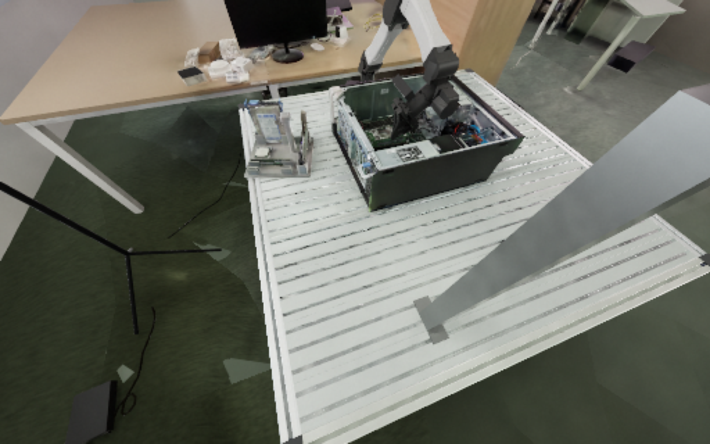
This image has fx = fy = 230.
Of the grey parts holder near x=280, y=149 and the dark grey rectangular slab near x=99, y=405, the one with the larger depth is the dark grey rectangular slab.
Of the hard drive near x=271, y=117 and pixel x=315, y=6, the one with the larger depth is pixel x=315, y=6.
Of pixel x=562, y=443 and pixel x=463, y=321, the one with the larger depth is pixel x=562, y=443.
